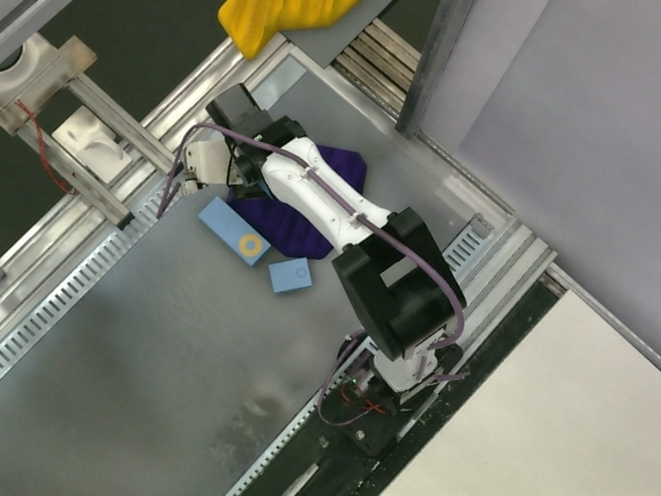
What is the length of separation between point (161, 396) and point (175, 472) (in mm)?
106

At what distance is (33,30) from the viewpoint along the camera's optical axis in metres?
0.280

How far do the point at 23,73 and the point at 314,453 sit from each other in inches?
27.25

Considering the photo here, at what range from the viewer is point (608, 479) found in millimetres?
1146

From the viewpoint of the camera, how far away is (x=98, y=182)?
3.852 ft

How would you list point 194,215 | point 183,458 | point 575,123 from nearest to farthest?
point 575,123
point 183,458
point 194,215

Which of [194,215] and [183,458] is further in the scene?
[194,215]

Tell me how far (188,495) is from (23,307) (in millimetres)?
359

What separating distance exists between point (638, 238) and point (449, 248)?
277 millimetres

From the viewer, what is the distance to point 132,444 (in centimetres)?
112.3

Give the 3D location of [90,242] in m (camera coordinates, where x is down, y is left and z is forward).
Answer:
(-0.008, 0.354, 1.187)

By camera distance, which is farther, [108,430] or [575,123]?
[108,430]

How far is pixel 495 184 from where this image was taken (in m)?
1.211

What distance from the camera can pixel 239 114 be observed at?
0.947m

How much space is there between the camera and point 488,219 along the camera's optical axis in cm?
122.1

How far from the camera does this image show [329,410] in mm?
1146

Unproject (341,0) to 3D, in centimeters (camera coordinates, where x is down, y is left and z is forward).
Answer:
(-38.3, -1.6, 125.7)
